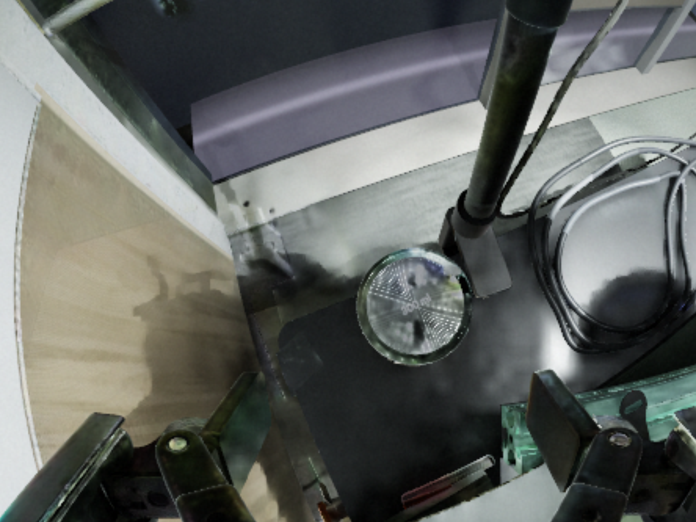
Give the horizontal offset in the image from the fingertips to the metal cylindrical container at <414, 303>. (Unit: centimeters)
Roughly 1.0 cm right for the metal cylindrical container at <414, 303>.

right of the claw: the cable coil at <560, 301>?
yes

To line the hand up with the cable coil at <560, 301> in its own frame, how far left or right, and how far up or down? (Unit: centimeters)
In gripper coordinates, pointing the fingers straight at the cable coil at <560, 301> calls for a shift of 11.6 cm right and 1.5 cm down.

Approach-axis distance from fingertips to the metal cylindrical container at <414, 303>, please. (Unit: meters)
0.068 m ahead.

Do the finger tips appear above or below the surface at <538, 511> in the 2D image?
In the 2D image, the finger tips are above the surface at <538, 511>.

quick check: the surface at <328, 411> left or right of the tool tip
Should be left.

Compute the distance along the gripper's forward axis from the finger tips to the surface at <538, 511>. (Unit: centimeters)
Looks like 1.9 cm.

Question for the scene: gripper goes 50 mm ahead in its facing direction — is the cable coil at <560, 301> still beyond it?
yes

